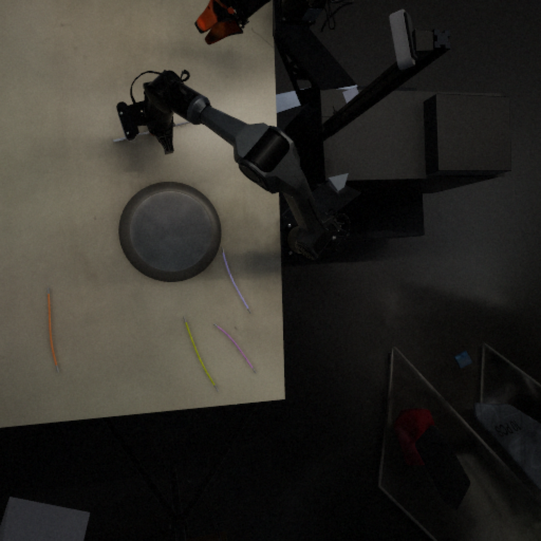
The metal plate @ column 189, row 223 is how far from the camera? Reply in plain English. It's about 111.7 cm away.
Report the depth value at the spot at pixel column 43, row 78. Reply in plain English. It's 104.7 cm away.
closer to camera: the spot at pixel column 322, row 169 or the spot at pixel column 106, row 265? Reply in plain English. The spot at pixel column 106, row 265.
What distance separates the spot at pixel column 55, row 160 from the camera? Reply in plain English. 105.7 cm from the camera.
